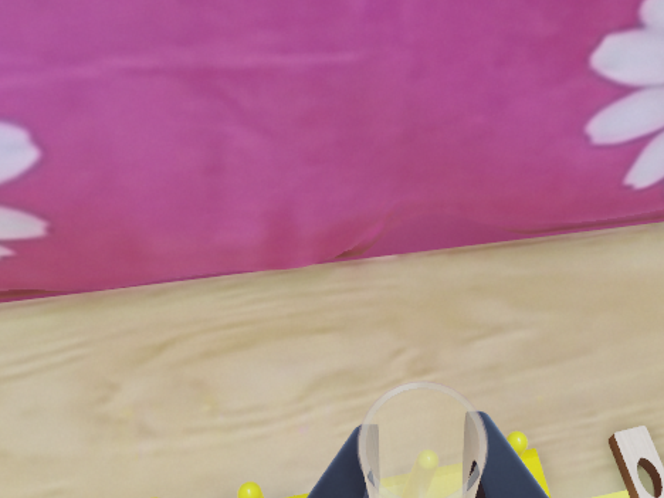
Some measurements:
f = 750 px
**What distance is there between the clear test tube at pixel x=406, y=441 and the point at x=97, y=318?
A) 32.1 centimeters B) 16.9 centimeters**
A)

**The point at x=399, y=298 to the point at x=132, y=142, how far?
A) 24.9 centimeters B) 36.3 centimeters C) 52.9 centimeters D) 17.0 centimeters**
D)

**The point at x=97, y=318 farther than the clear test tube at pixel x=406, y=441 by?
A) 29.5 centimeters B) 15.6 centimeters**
A)

